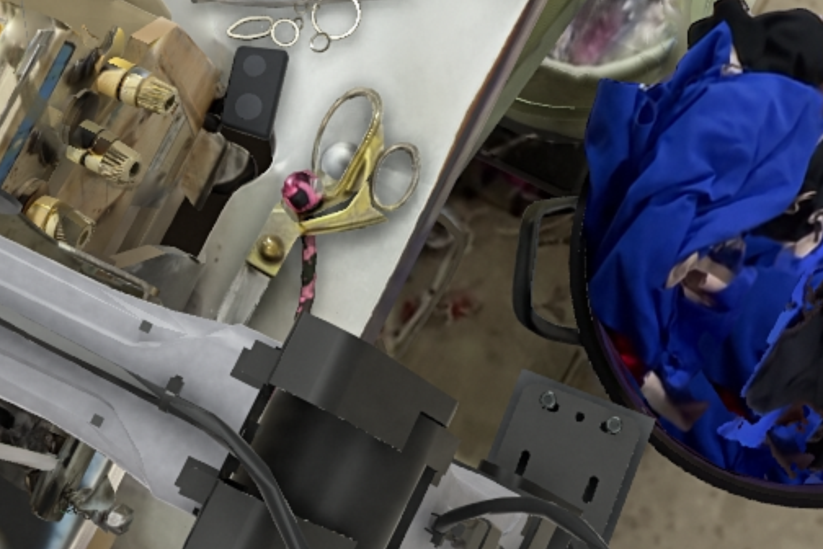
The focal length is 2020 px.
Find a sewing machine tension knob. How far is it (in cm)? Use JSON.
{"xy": [139, 80], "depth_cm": 94.5}
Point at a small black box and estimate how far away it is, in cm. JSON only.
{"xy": [249, 66], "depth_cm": 114.5}
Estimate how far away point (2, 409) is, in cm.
100.9
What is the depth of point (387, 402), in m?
0.691
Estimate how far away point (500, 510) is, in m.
0.750
